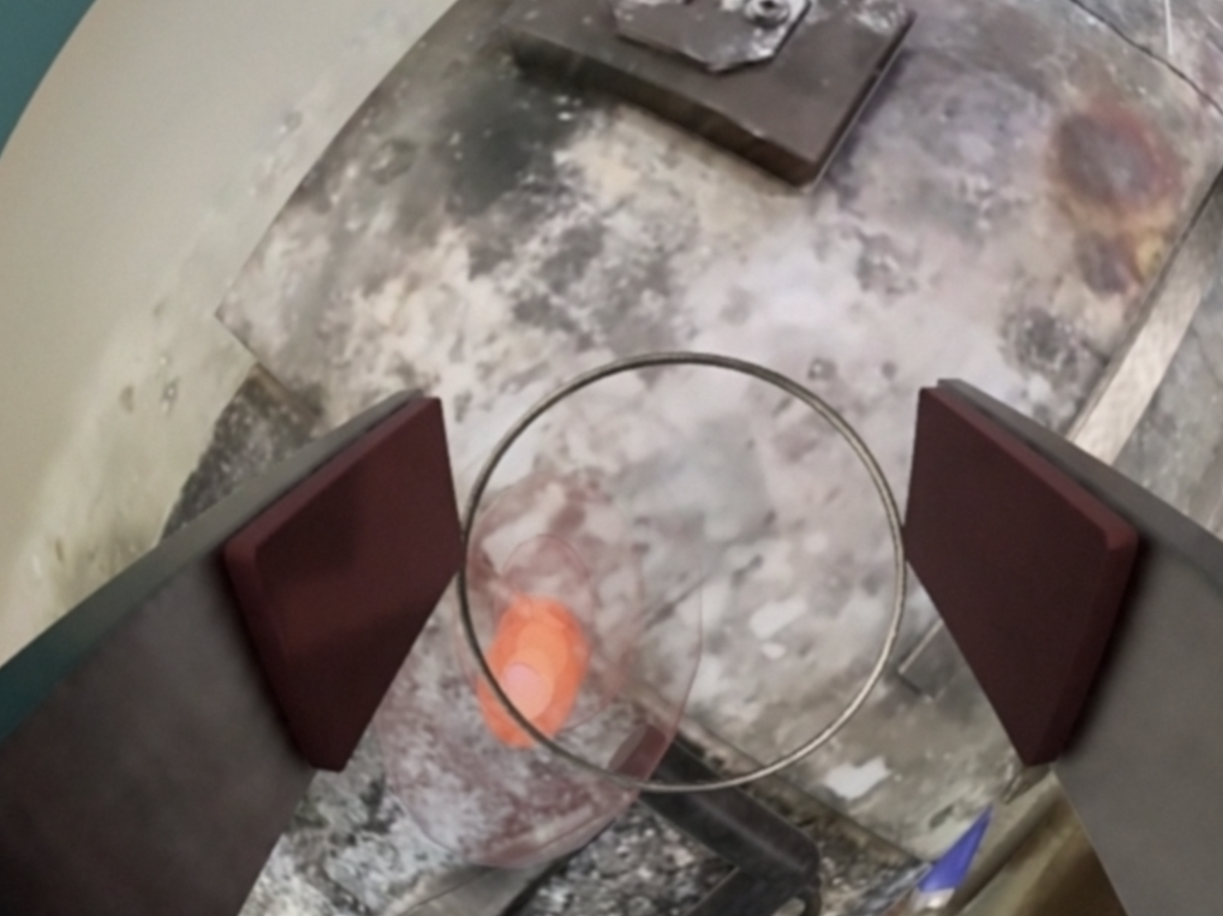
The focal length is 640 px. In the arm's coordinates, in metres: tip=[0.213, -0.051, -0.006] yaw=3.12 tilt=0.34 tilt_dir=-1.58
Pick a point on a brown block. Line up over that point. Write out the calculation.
Brown block: pixel (648, 14)
Going straight down, the gripper lands at: (683, 468)
Offset right in the image ≈ -0.004 m
Offset up in the image ≈ 0.083 m
Image right, in the arm's axes = (cos(yaw), sin(yaw)) = (cos(3.12), sin(3.12)) = (-1.000, 0.022)
Image up, in the arm's axes = (-sin(yaw), cos(yaw)) = (-0.022, -1.000)
Move = offset right * image right + offset up * image up = -0.004 * (-1.000, 0.022) + 0.083 * (-0.022, -1.000) = (0.002, -0.083) m
Goal = tip + move = (0.213, -0.051) + (0.002, -0.083) = (0.215, -0.134) m
Length of the move = sqrt(0.002^2 + (-0.083)^2) = 0.083 m
Lined up to begin with (within 0.02 m)? 0.083 >= 0.02, so no
